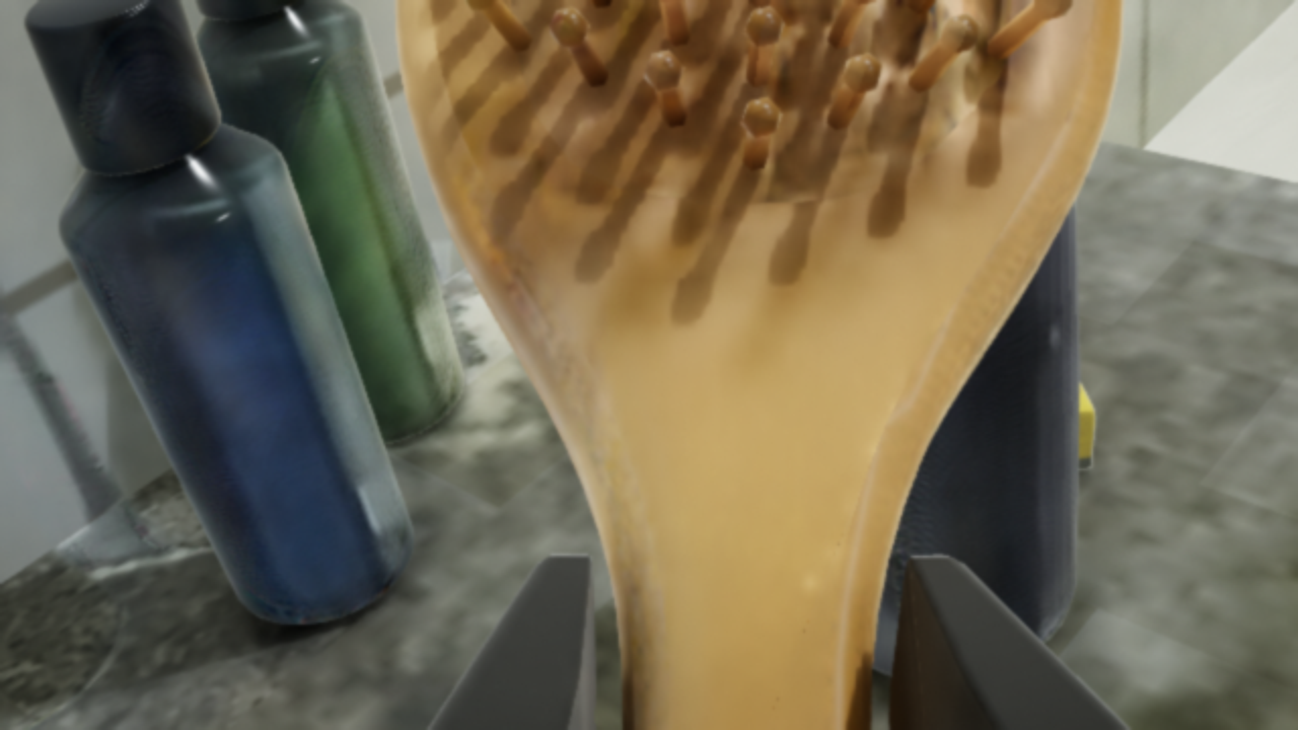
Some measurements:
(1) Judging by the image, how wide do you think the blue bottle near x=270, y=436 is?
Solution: About 4.6 cm
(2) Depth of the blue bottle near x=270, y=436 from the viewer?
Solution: About 34.4 cm
